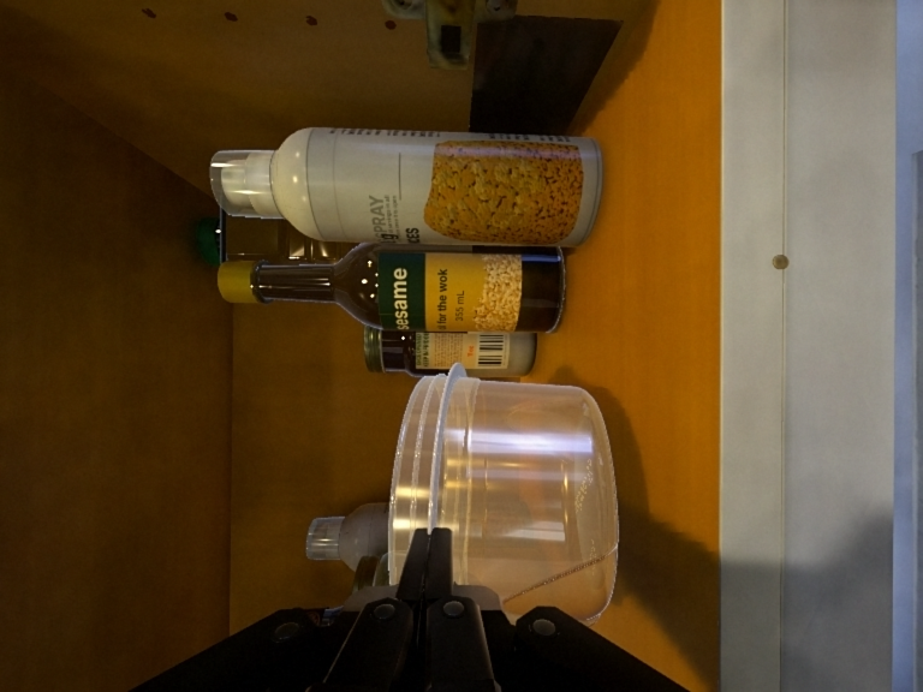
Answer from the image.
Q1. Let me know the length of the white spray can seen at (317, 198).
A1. ~19.3cm

